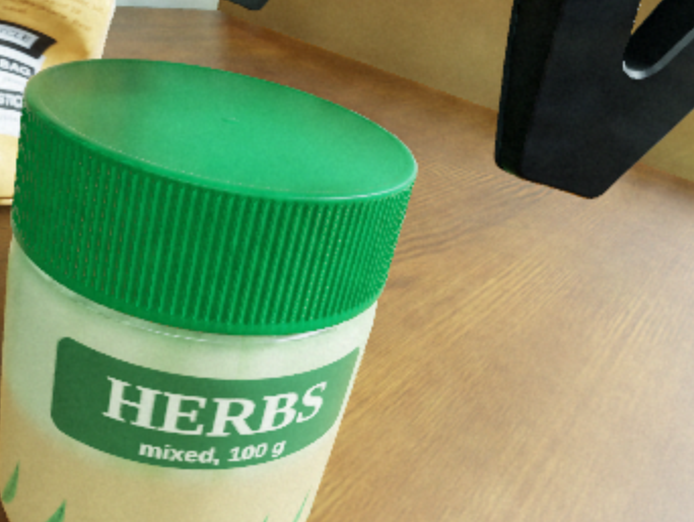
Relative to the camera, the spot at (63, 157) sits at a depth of 3.9 inches.
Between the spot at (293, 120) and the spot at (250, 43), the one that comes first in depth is the spot at (293, 120).
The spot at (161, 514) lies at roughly 4.7 inches from the camera.
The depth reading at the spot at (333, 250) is 4.2 inches.
